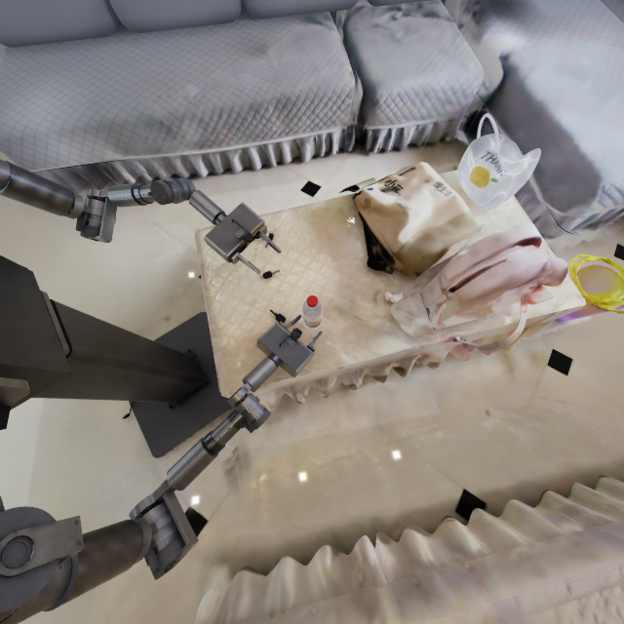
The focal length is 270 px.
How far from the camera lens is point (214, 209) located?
72.9 cm

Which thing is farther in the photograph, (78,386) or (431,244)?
(431,244)

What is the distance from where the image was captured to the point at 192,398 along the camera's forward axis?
1.19 metres

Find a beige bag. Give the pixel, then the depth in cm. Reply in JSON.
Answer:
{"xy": [440, 227], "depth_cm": 87.0}

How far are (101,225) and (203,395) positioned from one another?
2.495 feet

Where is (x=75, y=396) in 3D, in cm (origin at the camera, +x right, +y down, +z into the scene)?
(-60.1, 21.4, 67.6)

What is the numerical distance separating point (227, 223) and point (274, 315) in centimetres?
34.0

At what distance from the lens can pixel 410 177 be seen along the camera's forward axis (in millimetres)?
1016

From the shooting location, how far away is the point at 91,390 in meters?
0.70

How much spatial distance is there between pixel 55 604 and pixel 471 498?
1288 millimetres

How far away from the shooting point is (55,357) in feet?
1.62

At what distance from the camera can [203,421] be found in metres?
1.16

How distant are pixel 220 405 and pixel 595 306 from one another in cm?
165.8

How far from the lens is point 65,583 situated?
0.39 metres

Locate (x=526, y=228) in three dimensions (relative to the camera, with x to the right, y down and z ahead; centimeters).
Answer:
(56.1, -21.8, 69.6)

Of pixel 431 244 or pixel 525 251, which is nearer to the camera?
pixel 525 251

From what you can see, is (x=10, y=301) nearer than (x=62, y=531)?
No

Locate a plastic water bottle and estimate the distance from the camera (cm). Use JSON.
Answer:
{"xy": [315, 315], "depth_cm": 74.9}

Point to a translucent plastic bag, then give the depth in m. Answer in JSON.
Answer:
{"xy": [485, 172], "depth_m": 0.976}

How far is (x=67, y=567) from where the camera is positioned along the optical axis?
1.313ft
